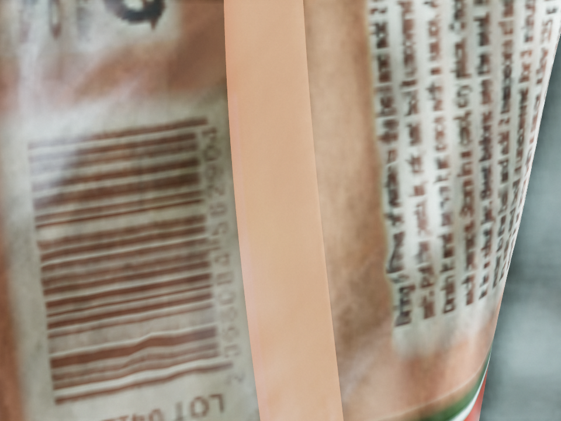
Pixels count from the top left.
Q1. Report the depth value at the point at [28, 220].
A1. Approximately 3.3 in

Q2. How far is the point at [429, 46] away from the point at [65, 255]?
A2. Approximately 1.8 in

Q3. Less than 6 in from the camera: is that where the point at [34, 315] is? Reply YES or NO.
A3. YES

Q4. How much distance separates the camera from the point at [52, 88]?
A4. Approximately 3.2 in

